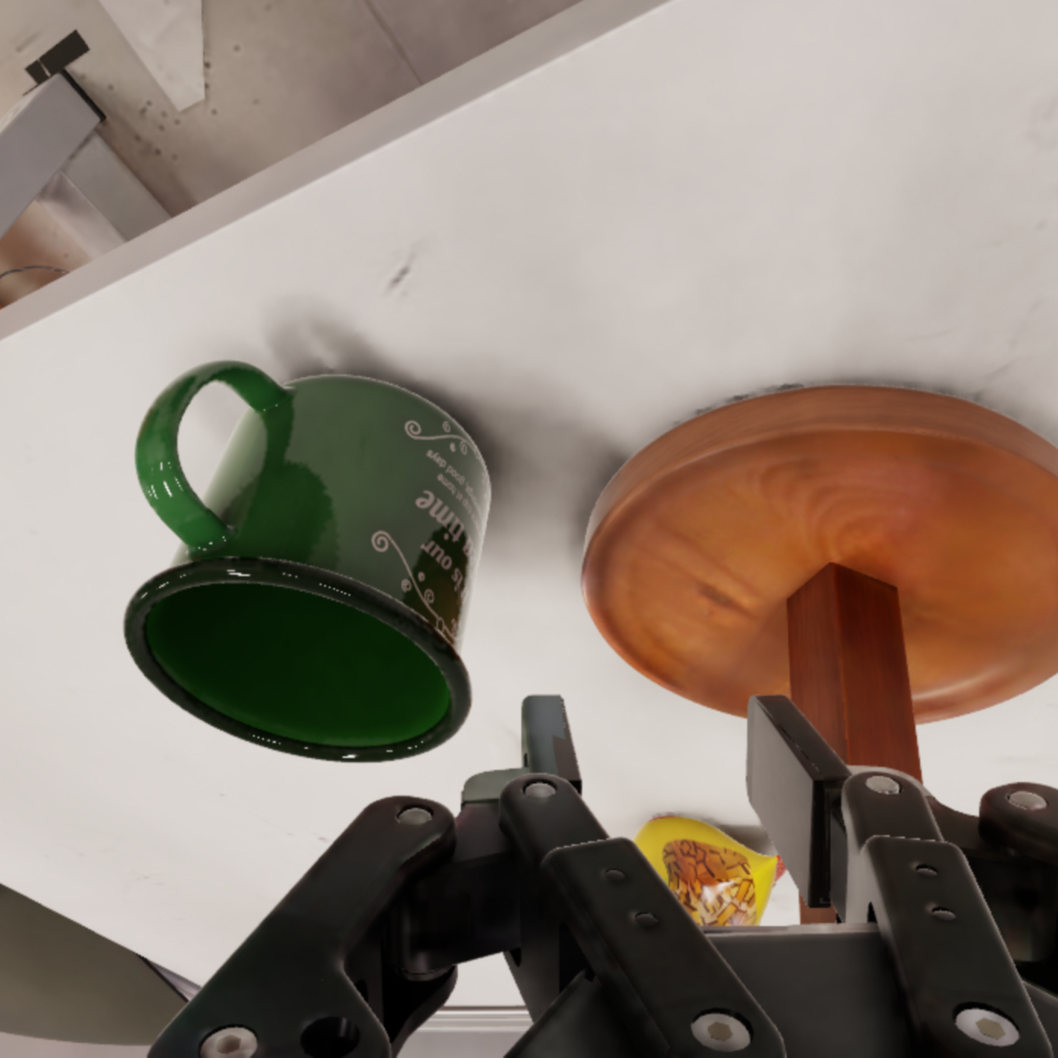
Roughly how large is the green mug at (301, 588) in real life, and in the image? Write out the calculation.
True size: about 11.0 cm
Opposite edges: (287, 753), (321, 374)
Size in the image = sqrt((321 - 287)^2 + (753 - 374)^2) = 381 px
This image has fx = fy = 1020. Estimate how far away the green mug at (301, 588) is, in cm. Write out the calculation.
Distance = focal length * true size / size in the image = 1020 * 11.0 / 381 = 29.4 cm
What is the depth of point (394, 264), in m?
0.261
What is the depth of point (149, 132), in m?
0.893
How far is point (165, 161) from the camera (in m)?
0.912
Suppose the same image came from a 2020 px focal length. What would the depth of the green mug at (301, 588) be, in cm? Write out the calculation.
Distance = focal length * true size / size in the image = 2020 * 11.0 / 381 = 58.3 cm
